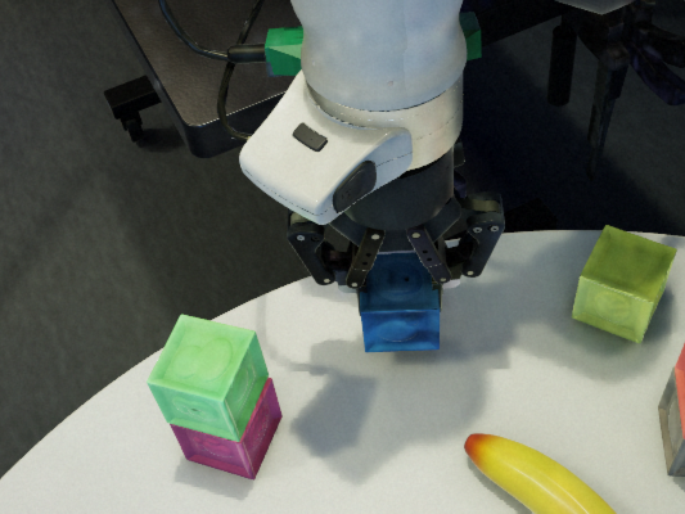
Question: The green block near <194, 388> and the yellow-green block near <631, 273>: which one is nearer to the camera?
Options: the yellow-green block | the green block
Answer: the green block

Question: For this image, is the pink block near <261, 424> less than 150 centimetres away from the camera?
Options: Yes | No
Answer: Yes

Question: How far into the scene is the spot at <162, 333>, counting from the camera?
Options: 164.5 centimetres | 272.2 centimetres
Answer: 164.5 centimetres

